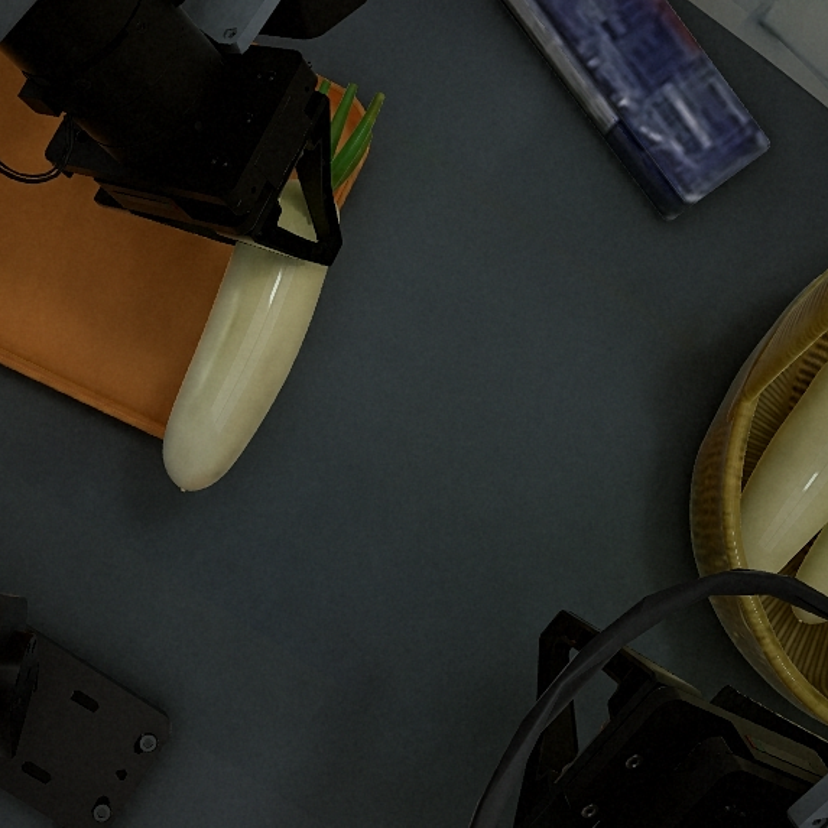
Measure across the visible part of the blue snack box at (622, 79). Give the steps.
Actual size ~ 7.3 cm
Opposite edges: (582, 110), (689, 30)
Size in pixels = sqrt((689 - 582)**2 + (110 - 30)**2) = 134 px
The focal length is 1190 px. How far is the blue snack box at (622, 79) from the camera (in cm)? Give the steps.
Depth = focal length * actual size / size in pixels = 1190 * 7.3 / 134 = 64.8 cm
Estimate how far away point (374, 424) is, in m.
0.64
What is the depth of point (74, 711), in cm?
58.5
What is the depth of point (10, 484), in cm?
60.8
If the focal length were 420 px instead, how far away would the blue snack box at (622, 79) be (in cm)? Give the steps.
Depth = focal length * actual size / size in pixels = 420 * 7.3 / 134 = 22.9 cm
